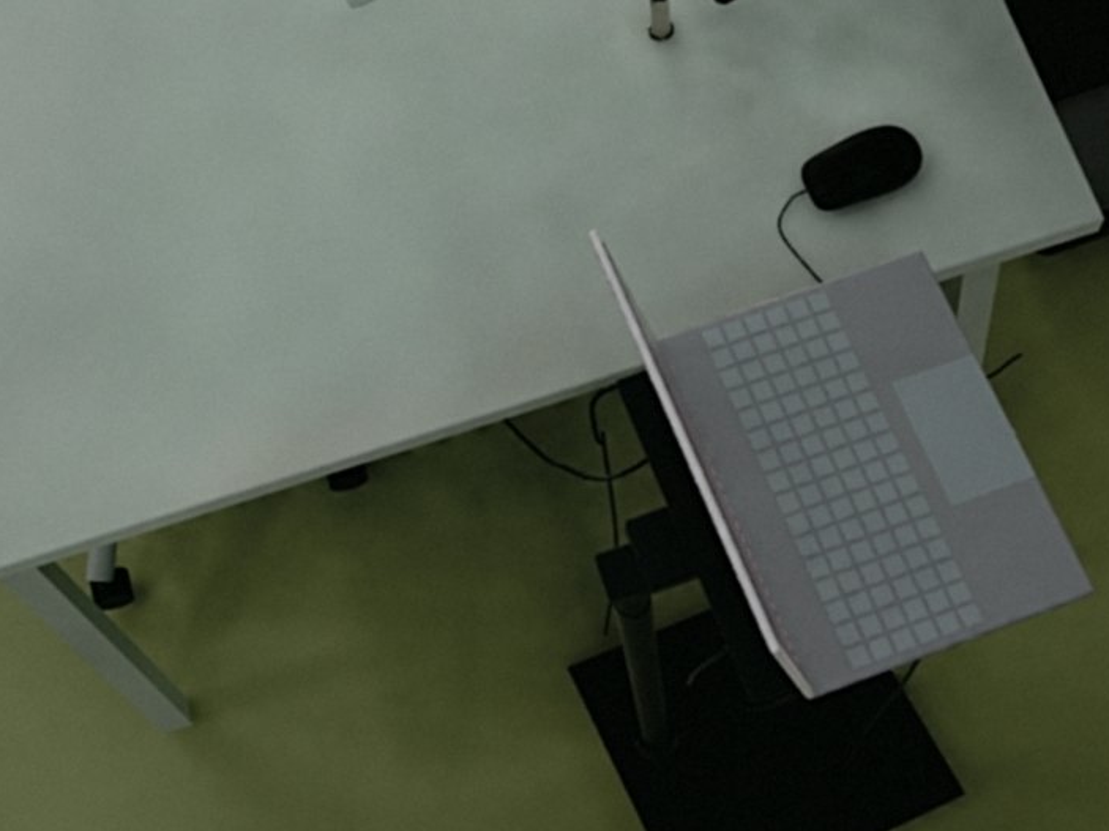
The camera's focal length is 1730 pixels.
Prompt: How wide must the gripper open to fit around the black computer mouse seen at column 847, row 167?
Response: 0.06 m

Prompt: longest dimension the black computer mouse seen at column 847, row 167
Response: 0.11 m

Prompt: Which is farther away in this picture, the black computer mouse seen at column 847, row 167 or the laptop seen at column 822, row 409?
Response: The black computer mouse

